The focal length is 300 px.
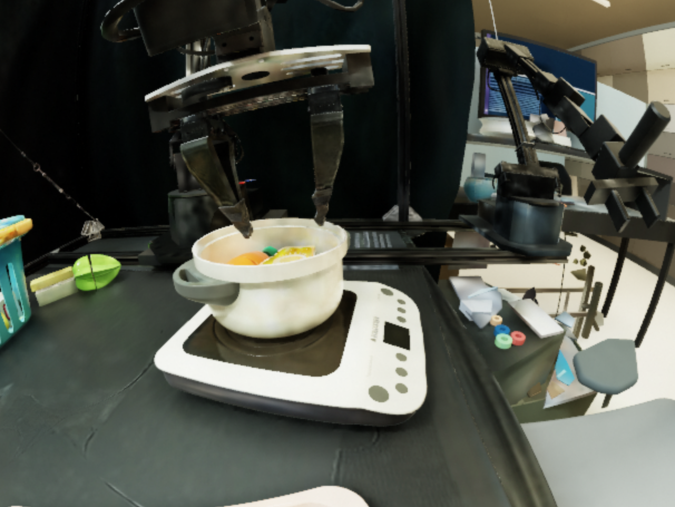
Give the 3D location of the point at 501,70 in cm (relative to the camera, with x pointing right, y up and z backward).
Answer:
(30.3, 33.8, -43.1)

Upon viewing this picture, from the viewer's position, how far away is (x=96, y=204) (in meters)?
0.591

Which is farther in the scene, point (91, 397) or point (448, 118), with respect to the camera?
point (448, 118)

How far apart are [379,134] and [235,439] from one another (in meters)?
0.538

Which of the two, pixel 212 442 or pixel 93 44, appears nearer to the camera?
pixel 212 442

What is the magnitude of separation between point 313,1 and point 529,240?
579 millimetres

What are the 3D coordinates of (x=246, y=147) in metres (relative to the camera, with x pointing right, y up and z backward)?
(-0.193, 0.226, -0.599)

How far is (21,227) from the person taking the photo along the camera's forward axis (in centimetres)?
21.5

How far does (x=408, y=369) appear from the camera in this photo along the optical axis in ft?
0.591

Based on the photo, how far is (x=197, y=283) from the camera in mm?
169

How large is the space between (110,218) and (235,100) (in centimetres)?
67.0

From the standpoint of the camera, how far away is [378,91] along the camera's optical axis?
50.8 centimetres

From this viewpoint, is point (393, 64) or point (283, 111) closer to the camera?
point (393, 64)

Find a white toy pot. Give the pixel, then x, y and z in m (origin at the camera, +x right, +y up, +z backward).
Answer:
(276, 302), at (-0.037, -0.030, -0.181)

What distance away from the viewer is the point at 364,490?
123 millimetres

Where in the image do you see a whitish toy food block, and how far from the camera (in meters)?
[47,293], 0.287 meters

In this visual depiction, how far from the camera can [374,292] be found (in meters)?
0.264

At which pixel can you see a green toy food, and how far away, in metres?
(81,266), 0.323 metres

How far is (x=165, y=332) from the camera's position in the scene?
25.8 centimetres

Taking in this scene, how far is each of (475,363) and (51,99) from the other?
0.897m
